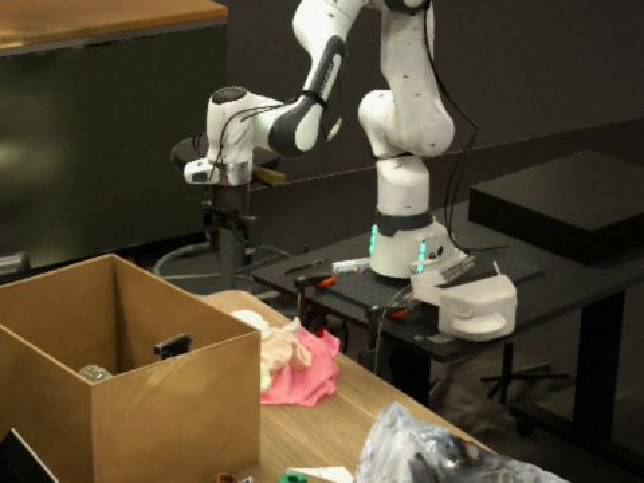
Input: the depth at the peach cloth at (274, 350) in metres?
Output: About 3.19 m from the camera.
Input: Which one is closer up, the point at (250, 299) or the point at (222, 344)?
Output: The point at (222, 344) is in front.
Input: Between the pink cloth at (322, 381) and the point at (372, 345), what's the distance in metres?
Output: Roughly 0.21 m in a straight line.
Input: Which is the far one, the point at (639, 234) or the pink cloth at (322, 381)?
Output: The point at (639, 234) sits farther back.
